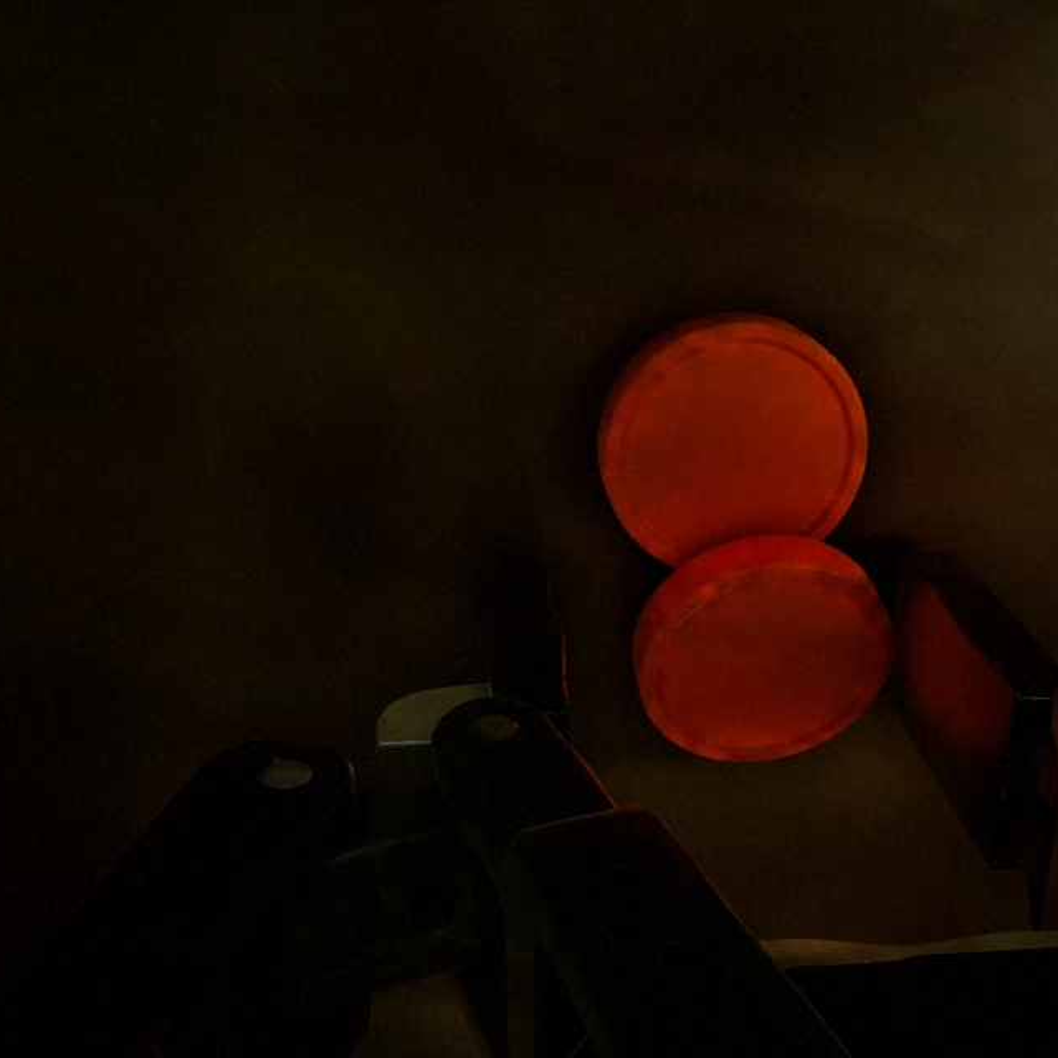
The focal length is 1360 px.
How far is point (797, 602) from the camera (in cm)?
16.1
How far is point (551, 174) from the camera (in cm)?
15.3
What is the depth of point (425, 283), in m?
0.16
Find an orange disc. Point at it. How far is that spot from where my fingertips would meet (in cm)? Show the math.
Where the fingertips would meet: at (715, 625), depth ≈ 17.2 cm
Orange disc: at (764, 693), depth ≈ 16.8 cm
Ahead = object depth - fingertip depth = 16.8 - 17.2 = -0.4 cm
Right of the fingertips ≈ 0.6 cm
Down from the fingertips ≈ 0.8 cm
Total distance = √(ahead² + right² + down²) = √((-0.4)² + 0.6² + 0.8²) = 1.1 cm
